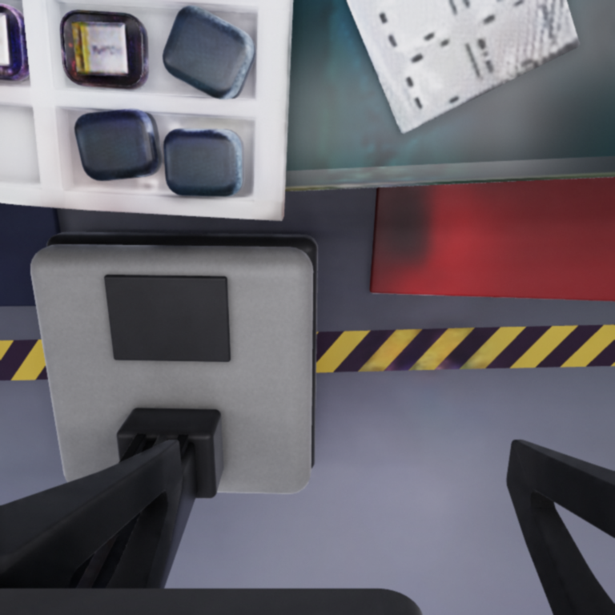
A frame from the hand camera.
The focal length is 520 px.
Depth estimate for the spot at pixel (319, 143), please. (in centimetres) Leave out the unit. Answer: 32.5
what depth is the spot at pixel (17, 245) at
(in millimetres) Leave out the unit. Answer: 1008
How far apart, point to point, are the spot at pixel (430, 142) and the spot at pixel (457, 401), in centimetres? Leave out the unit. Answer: 88.5
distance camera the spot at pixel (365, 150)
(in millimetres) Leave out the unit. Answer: 326
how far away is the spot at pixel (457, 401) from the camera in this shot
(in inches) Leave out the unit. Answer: 44.0
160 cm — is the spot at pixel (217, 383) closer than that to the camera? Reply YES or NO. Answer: YES
